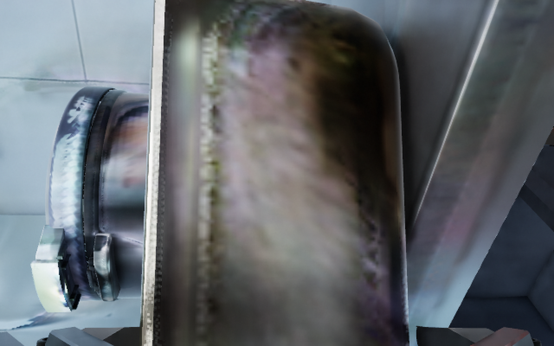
Point (112, 32) vs point (357, 227): how much deeper into the scene is the first? I need it in centimeters.
Roughly 73 cm
Determine whether point (459, 303) is located at a distance greater than 11 cm from the camera.
Yes
Point (543, 240) vs point (455, 22): how much deeper into the scene is the first? I need it in centimeters.
Roughly 64 cm
Which is the more faraway one, point (532, 131) or point (146, 110)?
Point (146, 110)
how far is it point (146, 110) to point (532, 131)
I need it in centimeters.
Roughly 64 cm
